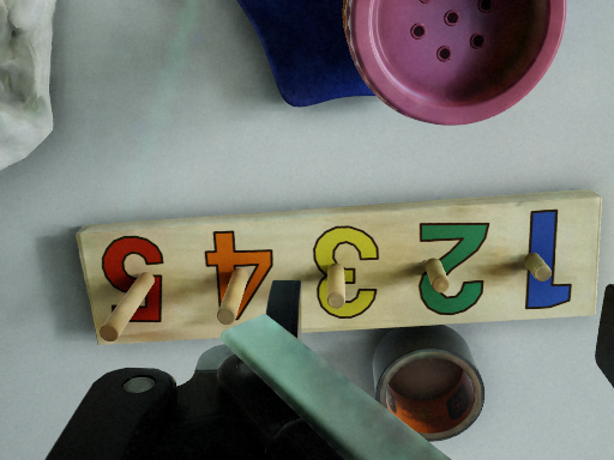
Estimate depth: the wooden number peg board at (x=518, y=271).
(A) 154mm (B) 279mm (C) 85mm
(B)
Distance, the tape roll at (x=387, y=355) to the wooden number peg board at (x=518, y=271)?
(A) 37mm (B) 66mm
(B)
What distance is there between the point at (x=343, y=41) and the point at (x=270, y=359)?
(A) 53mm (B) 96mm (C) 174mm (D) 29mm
(C)
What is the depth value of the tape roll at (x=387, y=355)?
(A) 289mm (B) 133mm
(A)
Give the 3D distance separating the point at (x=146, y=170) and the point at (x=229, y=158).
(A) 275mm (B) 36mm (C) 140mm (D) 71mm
(B)
